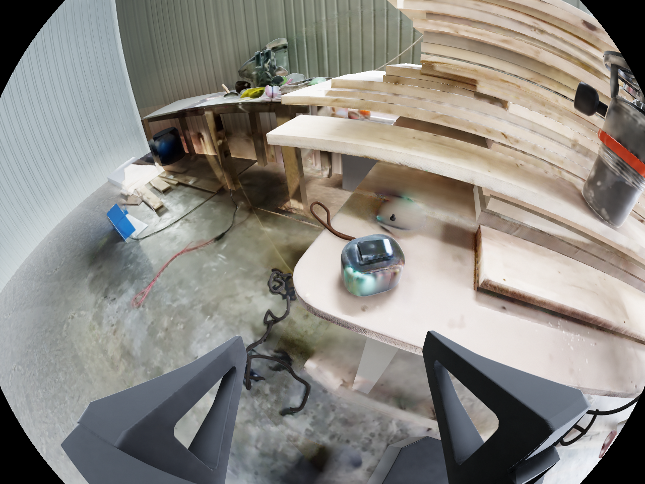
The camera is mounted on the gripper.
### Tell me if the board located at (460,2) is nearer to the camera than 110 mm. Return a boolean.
false

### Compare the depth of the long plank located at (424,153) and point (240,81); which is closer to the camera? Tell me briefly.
The long plank located at (424,153) is nearer.

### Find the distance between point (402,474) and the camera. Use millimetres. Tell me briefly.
442 mm or so.

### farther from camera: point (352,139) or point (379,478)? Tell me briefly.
That would be point (379,478).

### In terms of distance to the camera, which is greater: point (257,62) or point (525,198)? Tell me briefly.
Point (257,62), it's more distant.

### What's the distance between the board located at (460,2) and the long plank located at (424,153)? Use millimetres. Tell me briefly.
Around 310 mm, point to point.

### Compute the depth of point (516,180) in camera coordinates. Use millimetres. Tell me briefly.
About 238 mm from the camera.

